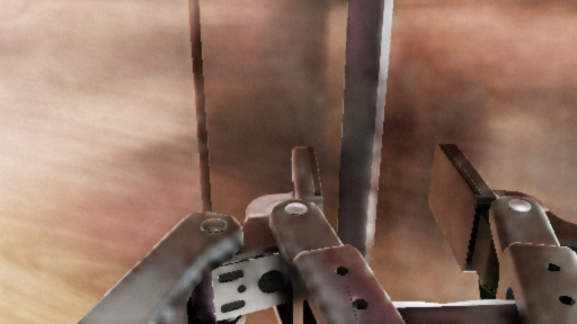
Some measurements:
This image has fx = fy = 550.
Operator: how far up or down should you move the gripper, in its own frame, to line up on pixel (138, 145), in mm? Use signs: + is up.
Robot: -21
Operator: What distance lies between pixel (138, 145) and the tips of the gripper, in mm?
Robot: 119
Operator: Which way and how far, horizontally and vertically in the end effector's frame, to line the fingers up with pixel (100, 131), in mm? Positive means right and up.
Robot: [-110, -18]
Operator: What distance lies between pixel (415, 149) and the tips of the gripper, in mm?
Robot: 23
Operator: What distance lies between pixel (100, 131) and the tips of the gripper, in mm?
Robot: 139
